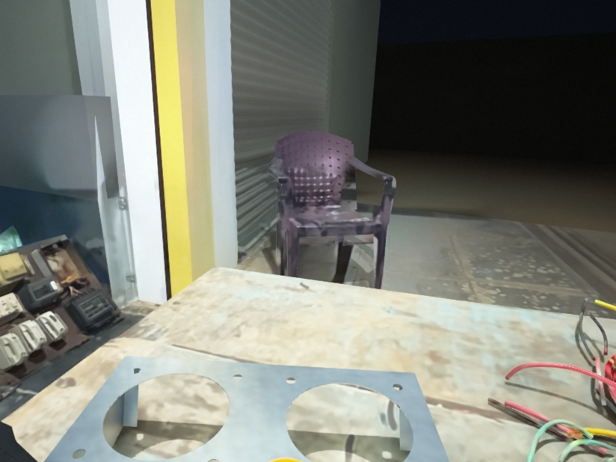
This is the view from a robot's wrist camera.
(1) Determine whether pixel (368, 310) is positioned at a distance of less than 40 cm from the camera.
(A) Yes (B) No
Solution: B
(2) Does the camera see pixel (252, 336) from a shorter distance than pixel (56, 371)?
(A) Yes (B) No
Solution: A
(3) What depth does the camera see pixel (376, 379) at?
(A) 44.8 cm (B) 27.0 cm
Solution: B
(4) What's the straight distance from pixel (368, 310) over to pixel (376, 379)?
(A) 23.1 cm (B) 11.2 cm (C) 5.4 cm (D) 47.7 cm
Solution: A
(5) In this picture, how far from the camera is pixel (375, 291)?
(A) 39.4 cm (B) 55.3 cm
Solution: B
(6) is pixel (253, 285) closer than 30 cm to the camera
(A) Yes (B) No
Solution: B
